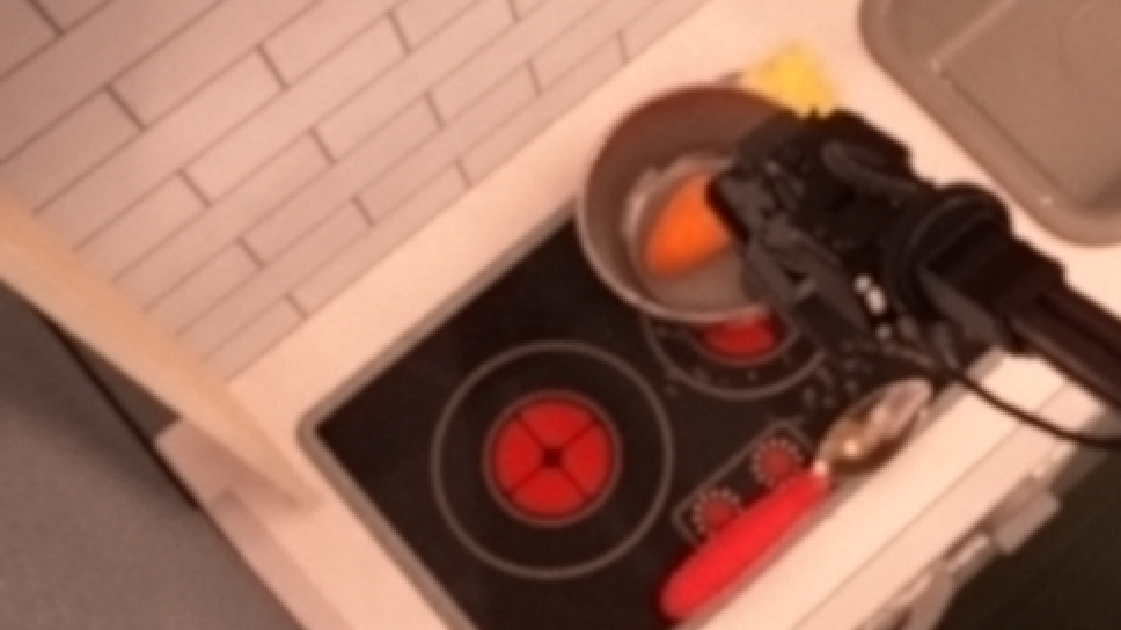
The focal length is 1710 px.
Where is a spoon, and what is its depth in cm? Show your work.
Location: (878, 427)
Opposite edges: (678, 616), (927, 384)
Span in pixels = sqrt((927 - 678)^2 + (616 - 384)^2) = 340 px
Actual span ≈ 15.7 cm
Depth = focal length * actual span / span in pixels = 1710 * 15.7 / 340 = 79.0 cm
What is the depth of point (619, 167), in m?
0.80
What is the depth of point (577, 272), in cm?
83.0
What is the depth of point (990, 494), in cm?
79.9
